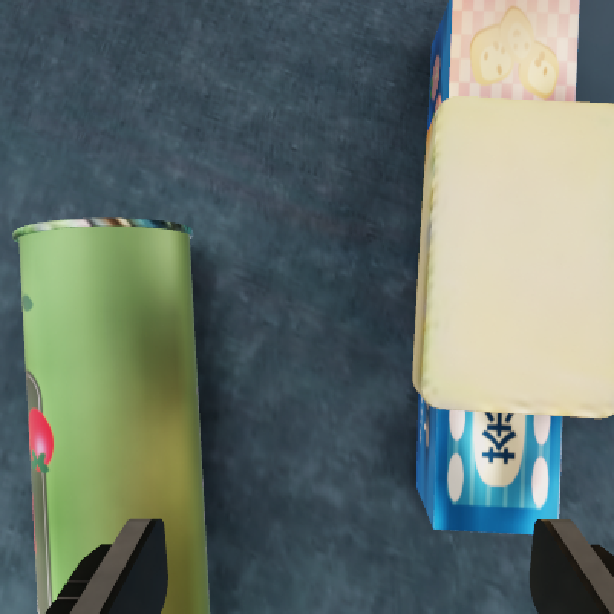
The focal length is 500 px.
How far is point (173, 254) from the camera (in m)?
0.21
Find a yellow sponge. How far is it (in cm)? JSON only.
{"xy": [555, 291], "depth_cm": 17.7}
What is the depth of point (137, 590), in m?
0.10
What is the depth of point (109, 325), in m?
0.19
